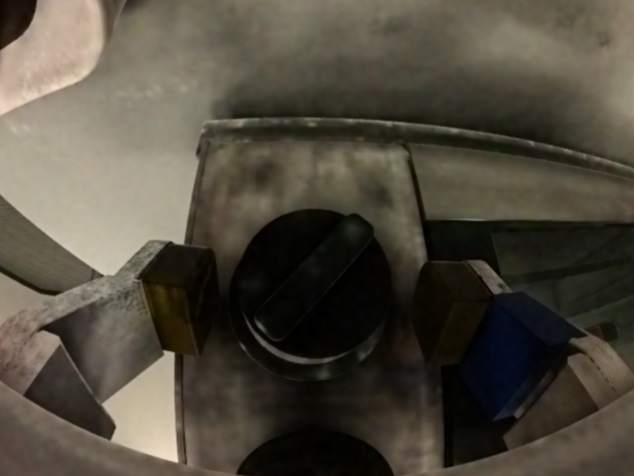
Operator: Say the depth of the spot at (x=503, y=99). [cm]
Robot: 9.6 centimetres
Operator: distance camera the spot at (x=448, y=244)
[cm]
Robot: 8.2 centimetres
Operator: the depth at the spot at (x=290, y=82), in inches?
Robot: 3.7 inches
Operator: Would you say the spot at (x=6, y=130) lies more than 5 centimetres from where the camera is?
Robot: Yep
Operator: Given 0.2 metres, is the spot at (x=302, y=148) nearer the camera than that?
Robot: Yep
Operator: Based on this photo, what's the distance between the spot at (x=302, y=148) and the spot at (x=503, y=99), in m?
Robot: 0.088 metres
